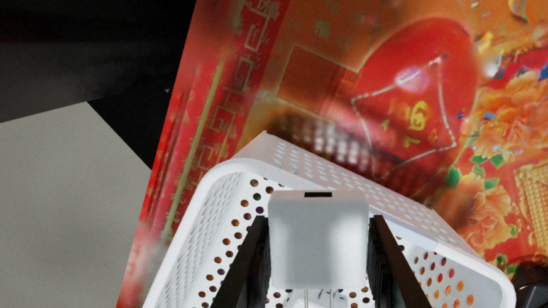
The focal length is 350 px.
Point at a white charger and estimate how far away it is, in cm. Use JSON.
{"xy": [329, 253], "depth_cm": 15.6}
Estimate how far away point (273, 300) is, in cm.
35.6
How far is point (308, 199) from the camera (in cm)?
15.2
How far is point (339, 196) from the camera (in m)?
0.155
